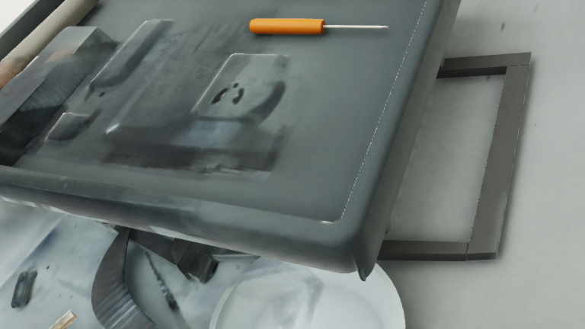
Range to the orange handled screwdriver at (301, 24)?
428 millimeters.

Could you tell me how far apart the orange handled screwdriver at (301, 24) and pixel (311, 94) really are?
77 millimeters.

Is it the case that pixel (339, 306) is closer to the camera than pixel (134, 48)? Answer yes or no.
Yes.

